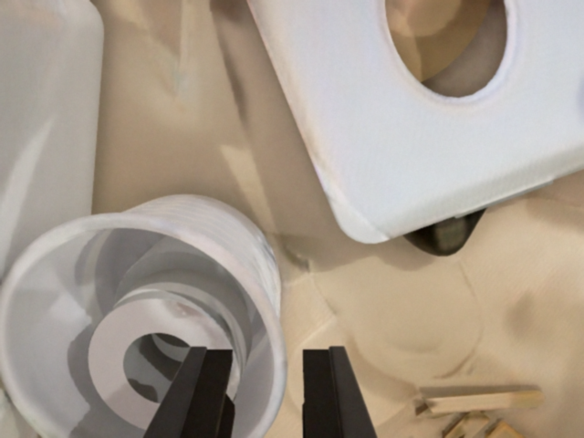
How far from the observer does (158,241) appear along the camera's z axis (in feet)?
0.728

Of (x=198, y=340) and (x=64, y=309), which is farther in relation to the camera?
(x=64, y=309)

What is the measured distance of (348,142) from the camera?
0.184 metres

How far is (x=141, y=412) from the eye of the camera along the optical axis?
182 millimetres

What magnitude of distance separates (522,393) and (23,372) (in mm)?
202

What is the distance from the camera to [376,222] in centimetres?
19.1

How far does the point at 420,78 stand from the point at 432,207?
4.9 cm

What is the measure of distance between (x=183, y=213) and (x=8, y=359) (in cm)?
7.4

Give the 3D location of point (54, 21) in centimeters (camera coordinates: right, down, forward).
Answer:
(-7.5, -6.3, 16.2)

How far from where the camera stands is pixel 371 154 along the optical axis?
18.3 cm

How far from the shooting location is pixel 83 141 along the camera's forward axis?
20.0 cm

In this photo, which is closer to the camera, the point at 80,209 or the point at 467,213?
the point at 467,213

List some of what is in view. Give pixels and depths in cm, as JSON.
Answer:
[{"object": "wooden scrap", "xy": [474, 418], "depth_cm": 23.2}, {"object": "broken wooden stick", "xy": [534, 400], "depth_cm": 22.7}]

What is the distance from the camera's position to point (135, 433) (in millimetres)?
190

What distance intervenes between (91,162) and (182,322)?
0.085 metres

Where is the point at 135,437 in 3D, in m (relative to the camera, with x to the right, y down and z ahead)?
(-0.058, 0.081, 0.189)

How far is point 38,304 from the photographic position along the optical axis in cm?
18.0

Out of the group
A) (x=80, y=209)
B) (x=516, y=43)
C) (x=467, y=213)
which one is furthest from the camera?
(x=80, y=209)
